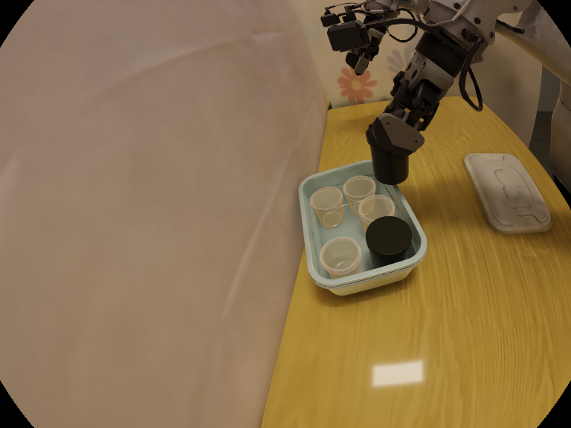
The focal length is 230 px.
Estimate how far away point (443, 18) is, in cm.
11.9
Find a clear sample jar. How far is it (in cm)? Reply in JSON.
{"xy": [357, 192], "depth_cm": 36.3}
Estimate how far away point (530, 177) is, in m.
0.28
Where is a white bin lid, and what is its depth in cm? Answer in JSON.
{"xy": [497, 194], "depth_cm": 29.8}
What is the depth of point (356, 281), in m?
0.25
